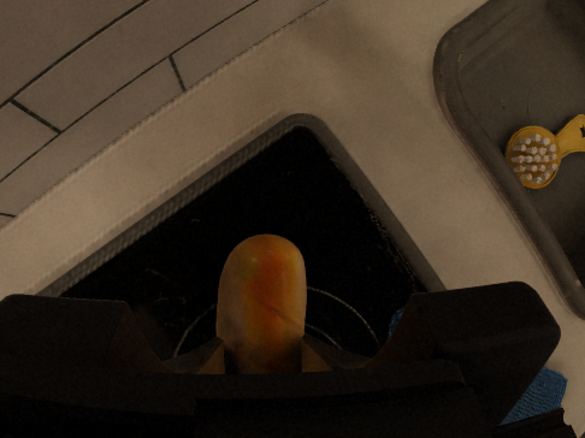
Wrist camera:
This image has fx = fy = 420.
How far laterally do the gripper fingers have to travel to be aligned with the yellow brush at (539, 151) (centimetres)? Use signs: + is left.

-17.8

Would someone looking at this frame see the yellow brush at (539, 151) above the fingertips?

Yes

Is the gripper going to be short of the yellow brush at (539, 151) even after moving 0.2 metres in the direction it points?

No

